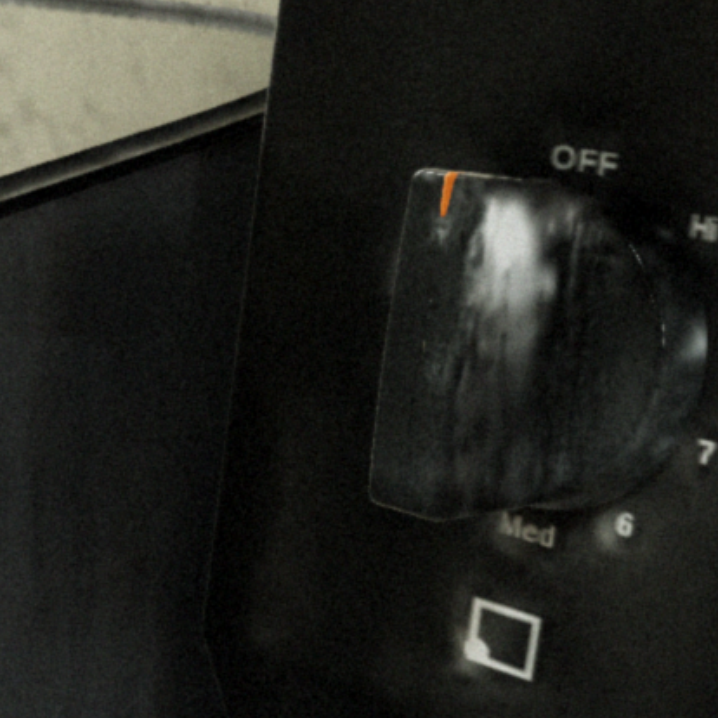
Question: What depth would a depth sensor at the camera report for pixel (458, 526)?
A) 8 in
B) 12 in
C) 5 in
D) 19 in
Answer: B)

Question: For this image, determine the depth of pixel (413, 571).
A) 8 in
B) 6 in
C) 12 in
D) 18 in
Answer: C)

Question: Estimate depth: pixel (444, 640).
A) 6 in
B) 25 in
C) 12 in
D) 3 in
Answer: C)

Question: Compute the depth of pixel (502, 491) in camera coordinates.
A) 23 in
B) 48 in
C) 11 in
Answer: C)

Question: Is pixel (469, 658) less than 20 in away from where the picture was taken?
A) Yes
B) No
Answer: A)

